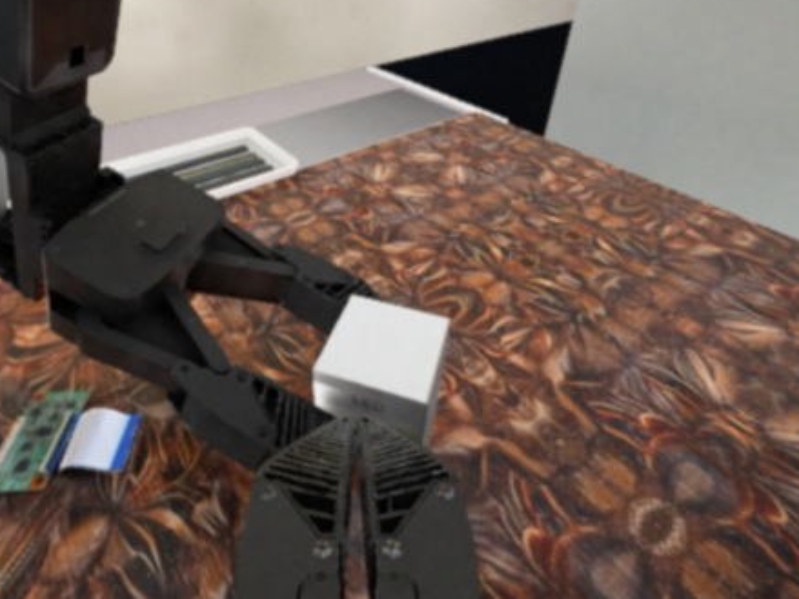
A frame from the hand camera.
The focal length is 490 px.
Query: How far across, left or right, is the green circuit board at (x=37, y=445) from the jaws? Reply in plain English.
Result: Seen from the wrist camera, the green circuit board at (x=37, y=445) is offset from the fingertips by 0.173 meters left.
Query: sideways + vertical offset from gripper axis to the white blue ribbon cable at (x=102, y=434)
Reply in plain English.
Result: In the wrist camera view, aligning the jaws with the white blue ribbon cable at (x=102, y=434) takes a move of 0.137 meters left and 0.049 meters down.
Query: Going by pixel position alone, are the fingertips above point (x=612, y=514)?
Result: Yes.
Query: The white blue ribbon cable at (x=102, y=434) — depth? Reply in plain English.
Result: In camera coordinates, the white blue ribbon cable at (x=102, y=434) has a depth of 0.264 meters.
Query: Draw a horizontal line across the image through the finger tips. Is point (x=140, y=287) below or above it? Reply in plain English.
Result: In the image, point (x=140, y=287) is above the finger tips.
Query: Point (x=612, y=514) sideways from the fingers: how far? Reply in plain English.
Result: The lateral offset of point (x=612, y=514) from the gripper fingertips is 0.127 meters right.
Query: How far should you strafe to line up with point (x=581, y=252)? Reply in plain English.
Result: In the left-right direction, point (x=581, y=252) is displaced from the claw by 0.193 meters right.
